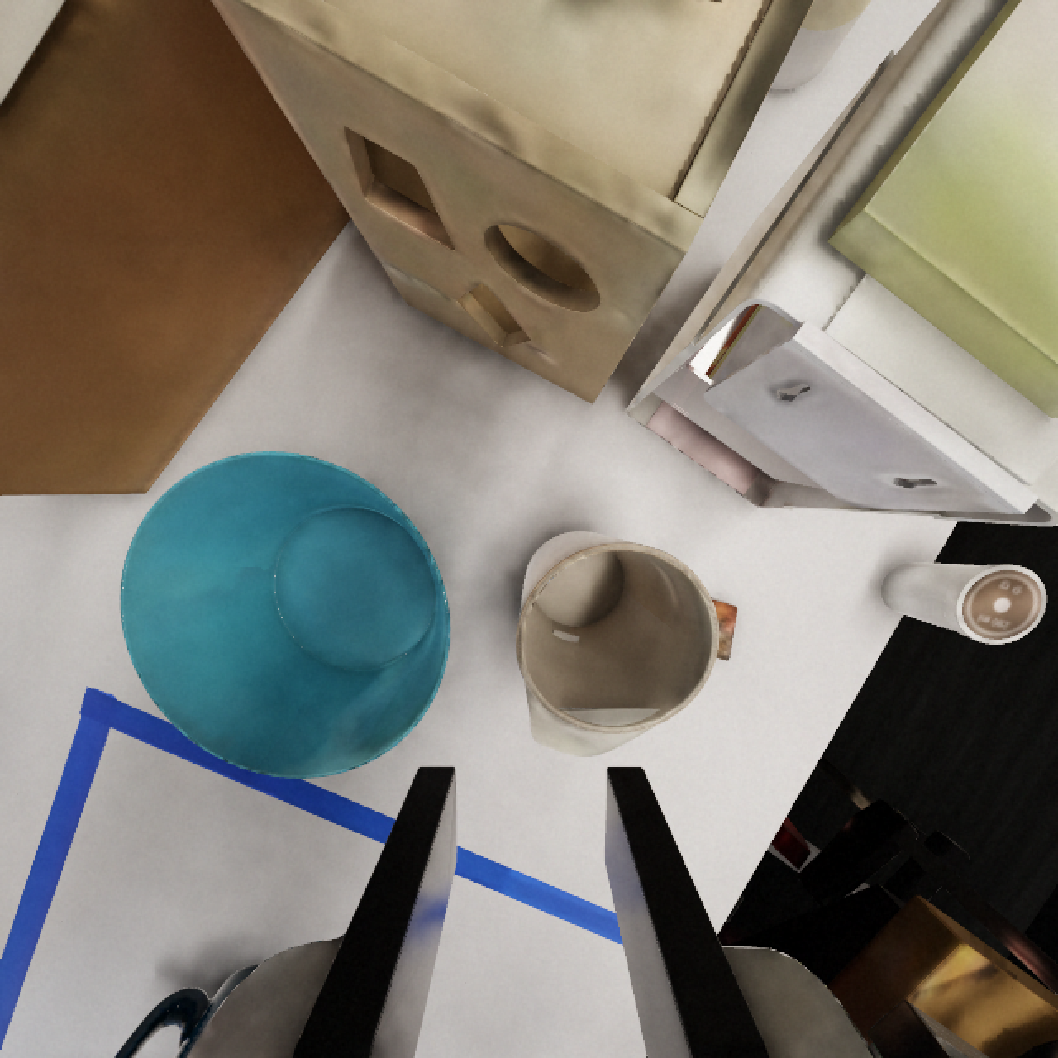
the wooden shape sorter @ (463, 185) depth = 104 mm.
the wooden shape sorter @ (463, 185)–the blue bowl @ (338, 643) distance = 265 mm.
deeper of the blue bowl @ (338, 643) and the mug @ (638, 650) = The blue bowl.
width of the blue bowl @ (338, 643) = 179 mm.
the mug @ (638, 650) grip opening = 82 mm.
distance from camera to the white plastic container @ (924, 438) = 92 mm.
